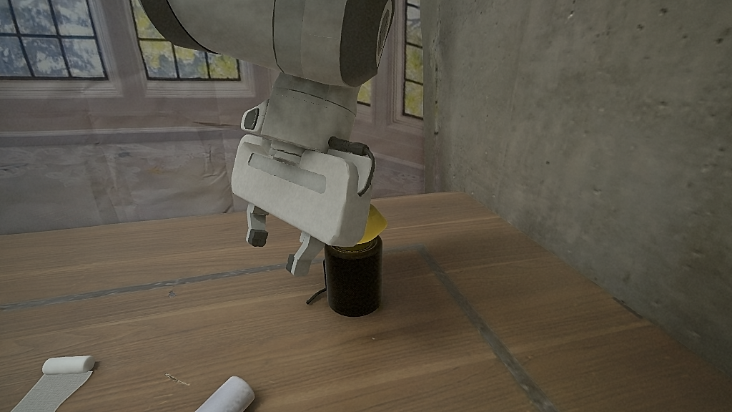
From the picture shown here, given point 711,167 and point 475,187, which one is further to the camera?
point 475,187

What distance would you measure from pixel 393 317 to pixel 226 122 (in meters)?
0.52

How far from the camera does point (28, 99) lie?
1.983ft

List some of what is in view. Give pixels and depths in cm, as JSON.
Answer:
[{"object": "black cylinder", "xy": [358, 272], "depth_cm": 43.7}, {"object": "white bandage", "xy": [63, 375], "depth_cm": 38.3}]

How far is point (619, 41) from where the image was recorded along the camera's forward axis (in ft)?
1.51

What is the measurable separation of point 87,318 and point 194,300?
0.451 ft

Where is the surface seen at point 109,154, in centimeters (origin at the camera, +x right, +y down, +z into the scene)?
(-51.6, -10.4, 67.7)

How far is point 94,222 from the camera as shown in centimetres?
73.2

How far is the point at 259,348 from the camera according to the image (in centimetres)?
41.8

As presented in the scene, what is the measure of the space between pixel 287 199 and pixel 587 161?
18.55 inches

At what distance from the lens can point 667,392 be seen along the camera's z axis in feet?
1.18

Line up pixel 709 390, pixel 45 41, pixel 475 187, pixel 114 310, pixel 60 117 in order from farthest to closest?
1. pixel 475 187
2. pixel 60 117
3. pixel 45 41
4. pixel 114 310
5. pixel 709 390

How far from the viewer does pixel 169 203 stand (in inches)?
29.57

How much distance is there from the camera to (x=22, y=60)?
581mm

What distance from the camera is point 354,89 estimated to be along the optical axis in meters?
0.33

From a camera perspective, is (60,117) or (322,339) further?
(60,117)

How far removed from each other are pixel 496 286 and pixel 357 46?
0.43m

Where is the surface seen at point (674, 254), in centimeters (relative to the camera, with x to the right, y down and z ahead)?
(38.3, 6.1, 41.8)
